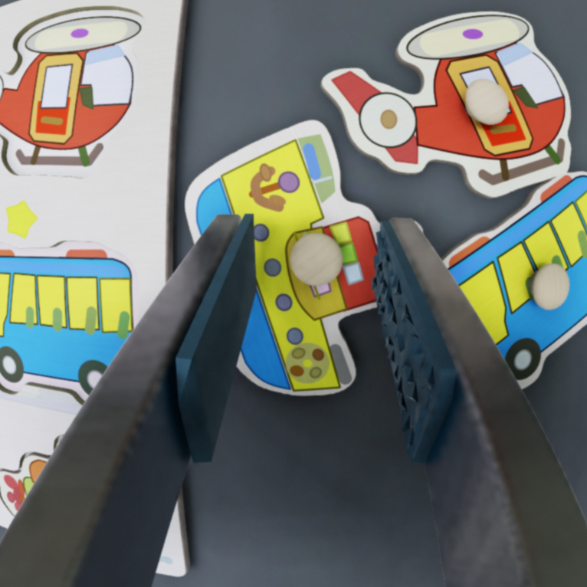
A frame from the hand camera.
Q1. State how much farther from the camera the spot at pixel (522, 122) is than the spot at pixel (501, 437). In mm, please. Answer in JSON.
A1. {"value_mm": 68}

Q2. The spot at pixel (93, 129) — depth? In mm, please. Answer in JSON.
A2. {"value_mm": 106}

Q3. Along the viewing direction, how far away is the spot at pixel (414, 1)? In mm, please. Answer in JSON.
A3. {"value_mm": 100}

